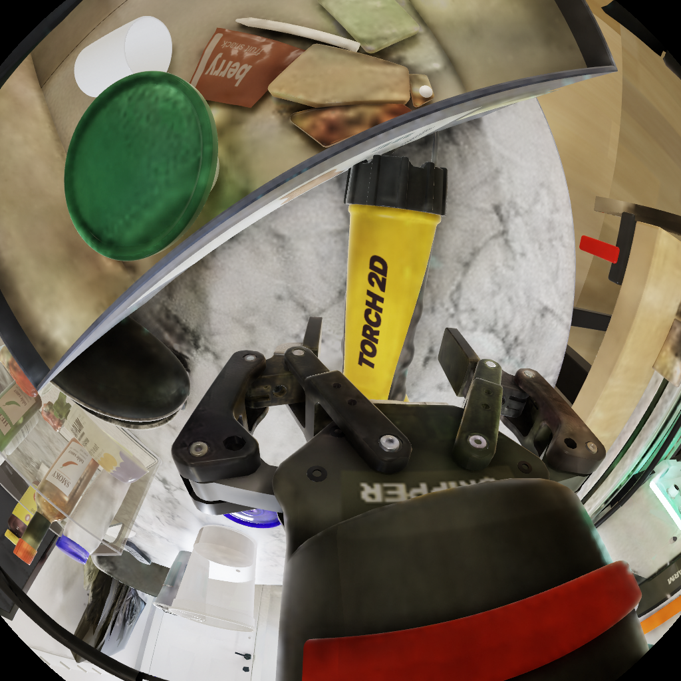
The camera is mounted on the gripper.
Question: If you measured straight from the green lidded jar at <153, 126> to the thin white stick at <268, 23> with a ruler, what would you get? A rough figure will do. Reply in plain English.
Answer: 4 inches or so.

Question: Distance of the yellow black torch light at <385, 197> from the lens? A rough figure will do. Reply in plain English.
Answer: Its depth is about 5 inches.

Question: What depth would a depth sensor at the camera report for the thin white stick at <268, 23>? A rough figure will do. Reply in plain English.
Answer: About 4 inches from the camera.

